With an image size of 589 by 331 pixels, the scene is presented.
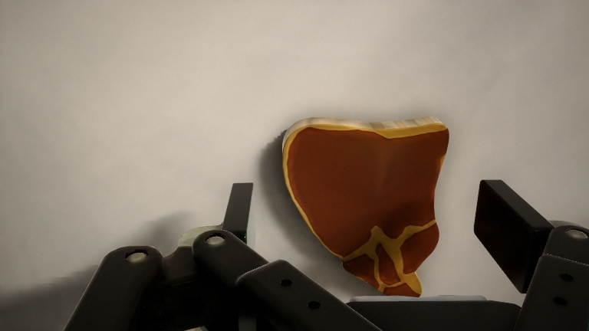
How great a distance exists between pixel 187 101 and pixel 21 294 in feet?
0.399

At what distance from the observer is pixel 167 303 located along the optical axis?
0.369ft

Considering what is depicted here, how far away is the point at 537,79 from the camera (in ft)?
0.604

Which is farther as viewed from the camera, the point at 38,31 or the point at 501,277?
the point at 501,277

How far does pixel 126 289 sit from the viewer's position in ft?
0.327

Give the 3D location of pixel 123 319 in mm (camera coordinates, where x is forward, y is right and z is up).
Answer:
(92, -33, -30)

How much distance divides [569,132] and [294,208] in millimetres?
118

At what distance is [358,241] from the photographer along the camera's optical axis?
0.638 feet

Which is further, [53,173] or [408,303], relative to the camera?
[53,173]

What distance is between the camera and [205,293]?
11.6cm

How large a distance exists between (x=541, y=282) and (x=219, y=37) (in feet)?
0.437

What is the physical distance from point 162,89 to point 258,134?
4.1cm

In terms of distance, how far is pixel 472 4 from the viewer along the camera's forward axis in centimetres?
17.4

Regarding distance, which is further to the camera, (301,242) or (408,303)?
(301,242)

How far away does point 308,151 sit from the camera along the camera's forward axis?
0.180 meters

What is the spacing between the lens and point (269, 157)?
0.633 feet

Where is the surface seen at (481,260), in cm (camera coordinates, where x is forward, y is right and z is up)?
(21.3, 8.5, -4.3)

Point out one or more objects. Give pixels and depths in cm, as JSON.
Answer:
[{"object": "brown toy steak", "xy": [377, 178], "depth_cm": 18.5}]
